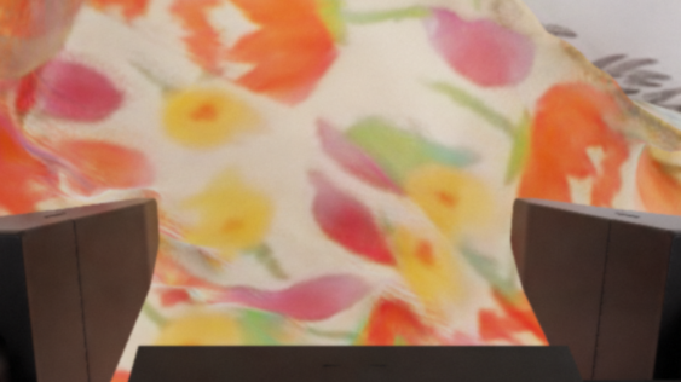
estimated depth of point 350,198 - 0.28 m.
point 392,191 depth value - 0.27 m.
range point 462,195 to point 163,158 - 0.07 m.
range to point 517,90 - 0.26 m.
